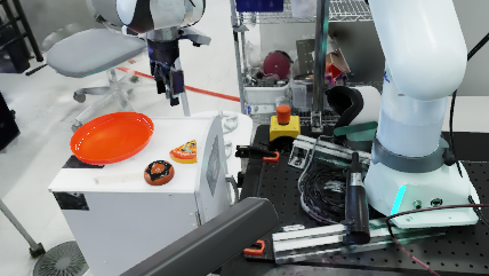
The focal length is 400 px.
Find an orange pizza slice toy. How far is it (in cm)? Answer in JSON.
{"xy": [190, 155], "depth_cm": 84.0}
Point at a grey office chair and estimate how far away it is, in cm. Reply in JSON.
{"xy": [73, 60], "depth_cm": 211.9}
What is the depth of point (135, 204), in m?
0.80
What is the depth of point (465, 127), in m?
2.24
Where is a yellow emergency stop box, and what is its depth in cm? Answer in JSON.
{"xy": [283, 129], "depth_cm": 100.5}
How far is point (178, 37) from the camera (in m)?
0.96
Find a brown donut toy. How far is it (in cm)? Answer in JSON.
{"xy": [160, 176], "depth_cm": 77.9}
